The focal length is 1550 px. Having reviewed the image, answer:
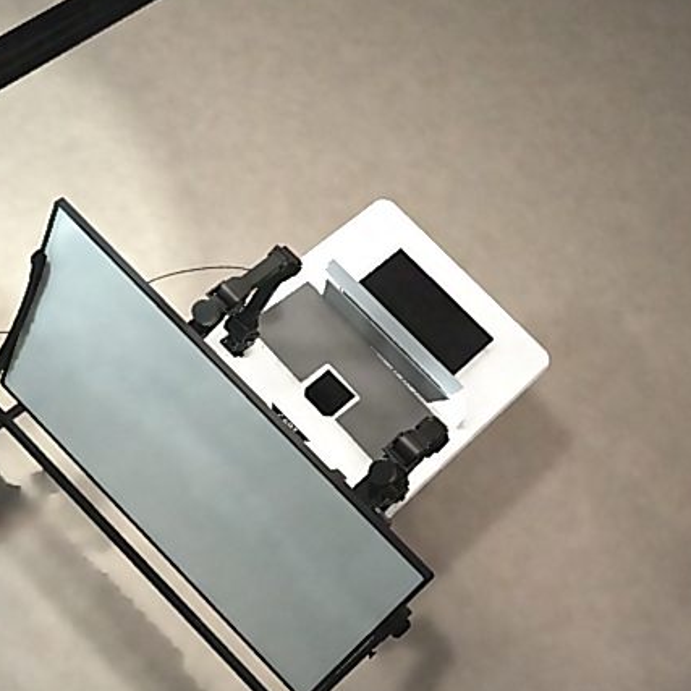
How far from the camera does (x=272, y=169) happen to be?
214.28 inches

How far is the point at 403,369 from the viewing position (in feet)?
13.966

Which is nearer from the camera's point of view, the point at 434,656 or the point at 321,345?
the point at 321,345

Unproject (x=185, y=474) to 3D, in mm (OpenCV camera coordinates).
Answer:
(-396, 320, 3820)

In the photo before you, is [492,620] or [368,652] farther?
[492,620]

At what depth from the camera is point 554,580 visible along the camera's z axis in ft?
16.342

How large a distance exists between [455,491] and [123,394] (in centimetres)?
156.5

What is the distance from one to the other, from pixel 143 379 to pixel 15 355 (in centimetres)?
55.1

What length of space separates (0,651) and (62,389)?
33.48 inches

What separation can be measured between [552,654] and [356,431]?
3.861ft

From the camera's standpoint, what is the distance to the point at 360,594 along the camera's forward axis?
3576mm

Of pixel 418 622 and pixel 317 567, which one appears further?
pixel 418 622

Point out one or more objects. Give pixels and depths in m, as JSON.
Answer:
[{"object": "grey mat", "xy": [322, 342], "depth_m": 4.265}, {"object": "whiteboard", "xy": [193, 484], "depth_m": 3.819}]

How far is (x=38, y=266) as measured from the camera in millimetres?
3693

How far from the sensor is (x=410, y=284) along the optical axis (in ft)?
14.544

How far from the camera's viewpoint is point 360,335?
431.0 cm

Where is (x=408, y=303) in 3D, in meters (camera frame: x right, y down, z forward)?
(0.179, -0.119, 4.398)

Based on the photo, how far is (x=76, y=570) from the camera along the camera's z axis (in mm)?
4522
